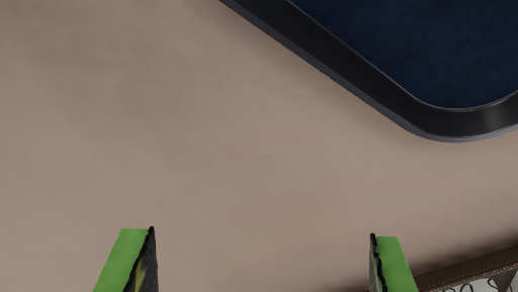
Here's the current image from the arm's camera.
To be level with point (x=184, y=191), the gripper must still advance 18.5 centimeters.
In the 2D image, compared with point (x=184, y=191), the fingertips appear lower.
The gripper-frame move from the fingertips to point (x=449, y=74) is 9.6 centimeters right, 0.4 centimeters up and 17.0 centimeters forward.
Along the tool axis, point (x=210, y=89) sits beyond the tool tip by 16.8 centimeters.
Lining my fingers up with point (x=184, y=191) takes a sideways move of 4.1 centimeters left.
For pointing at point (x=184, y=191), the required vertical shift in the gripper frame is down.
